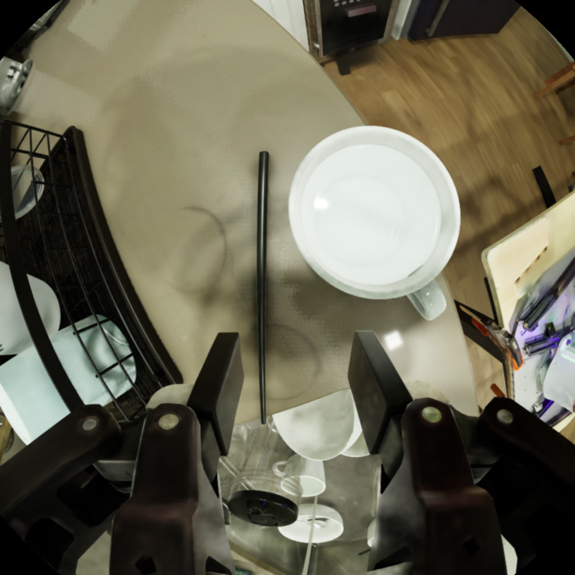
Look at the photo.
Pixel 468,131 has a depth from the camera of 87.1 cm.
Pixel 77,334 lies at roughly 15.1 cm from the camera.
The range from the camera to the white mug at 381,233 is 13.0 cm.
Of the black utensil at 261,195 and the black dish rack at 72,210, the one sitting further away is the black dish rack.
